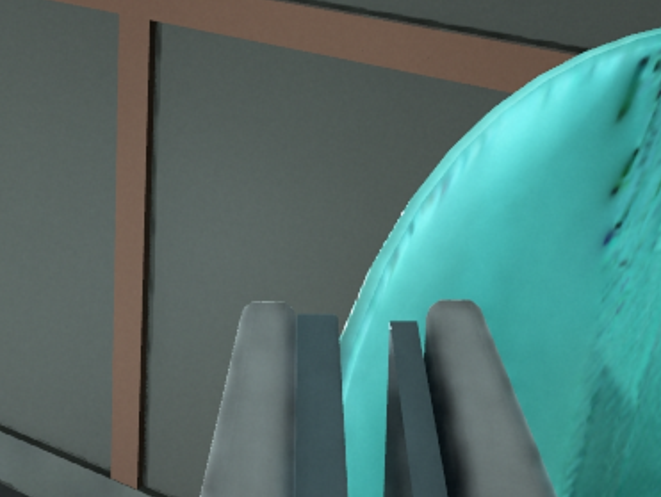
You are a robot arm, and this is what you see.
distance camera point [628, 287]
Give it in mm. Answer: About 177 mm
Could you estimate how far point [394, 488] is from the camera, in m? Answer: About 0.085 m
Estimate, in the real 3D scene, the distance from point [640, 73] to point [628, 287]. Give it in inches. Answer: About 1.6 in
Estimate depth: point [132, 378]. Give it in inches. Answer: About 35.7 in
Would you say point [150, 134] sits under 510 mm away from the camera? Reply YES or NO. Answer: NO
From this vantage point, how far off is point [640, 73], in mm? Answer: About 148 mm
